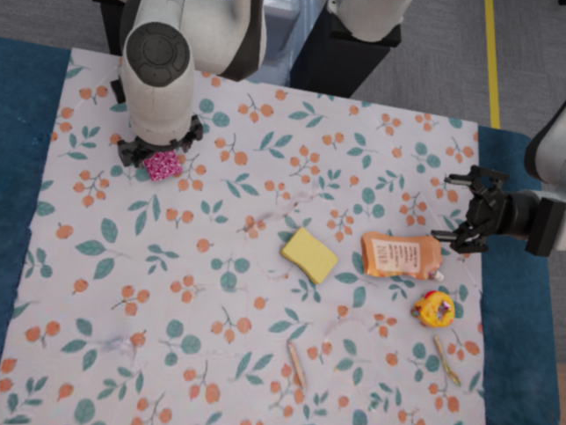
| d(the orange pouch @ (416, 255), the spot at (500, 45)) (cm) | 171.9 |
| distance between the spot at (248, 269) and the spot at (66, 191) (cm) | 35.7 |
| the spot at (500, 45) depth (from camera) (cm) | 214.1 |
